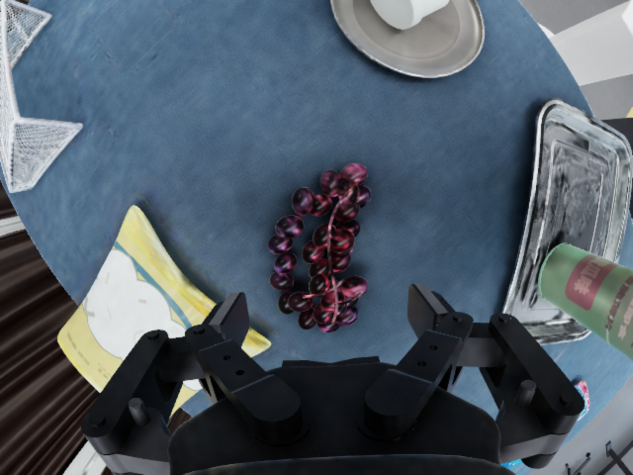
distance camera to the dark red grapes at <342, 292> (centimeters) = 22.3
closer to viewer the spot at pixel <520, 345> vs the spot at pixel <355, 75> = spot at pixel <520, 345>
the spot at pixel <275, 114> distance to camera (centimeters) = 21.6
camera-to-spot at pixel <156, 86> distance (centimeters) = 20.9
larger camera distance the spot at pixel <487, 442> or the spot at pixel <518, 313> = spot at pixel <518, 313>
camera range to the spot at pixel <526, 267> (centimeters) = 24.0
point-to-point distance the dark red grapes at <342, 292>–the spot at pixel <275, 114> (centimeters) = 14.9
